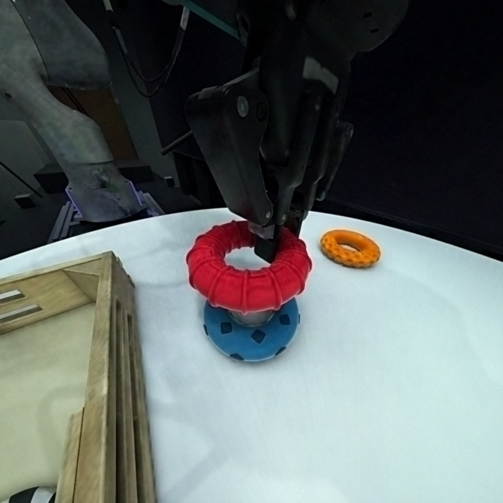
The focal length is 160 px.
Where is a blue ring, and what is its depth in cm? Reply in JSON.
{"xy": [244, 347], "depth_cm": 12.5}
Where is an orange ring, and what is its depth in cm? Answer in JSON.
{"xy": [334, 251], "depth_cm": 24.4}
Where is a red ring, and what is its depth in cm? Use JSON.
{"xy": [277, 284], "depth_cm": 9.1}
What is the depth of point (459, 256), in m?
0.276
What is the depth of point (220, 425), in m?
0.108
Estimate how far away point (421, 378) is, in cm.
13.3
